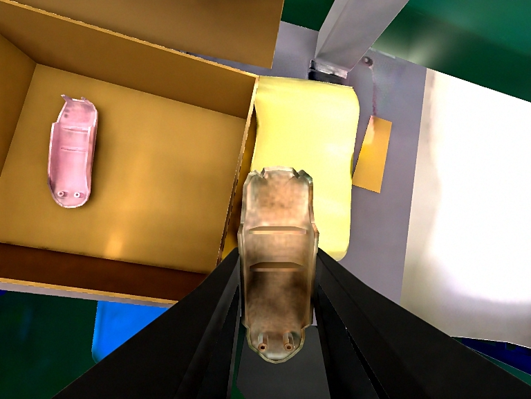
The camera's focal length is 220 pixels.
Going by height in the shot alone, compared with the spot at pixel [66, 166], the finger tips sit lower.
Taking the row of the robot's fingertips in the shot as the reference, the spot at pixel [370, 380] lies below it.
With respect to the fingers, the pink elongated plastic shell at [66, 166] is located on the left.
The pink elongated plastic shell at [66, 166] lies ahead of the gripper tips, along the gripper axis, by 111 mm.
